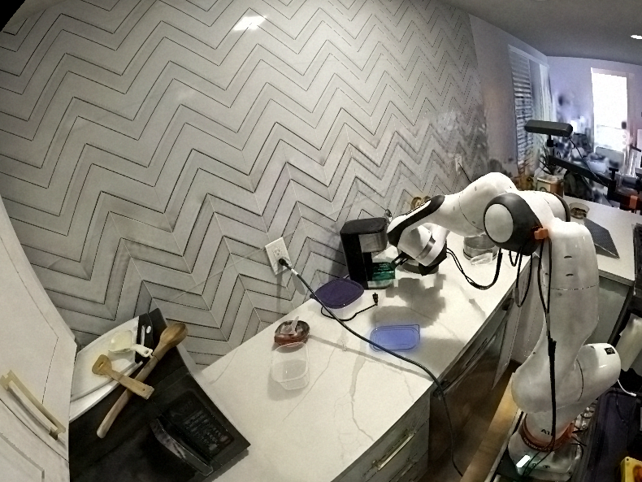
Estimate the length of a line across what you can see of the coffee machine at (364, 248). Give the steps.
Physical size ≈ 28.5 cm
Endpoints: (362, 218), (368, 290)
Apparent size = √((368 − 362)² + (290 − 218)²) = 72 px
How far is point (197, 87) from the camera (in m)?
0.664
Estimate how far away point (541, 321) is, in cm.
136.5
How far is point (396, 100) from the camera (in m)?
1.191
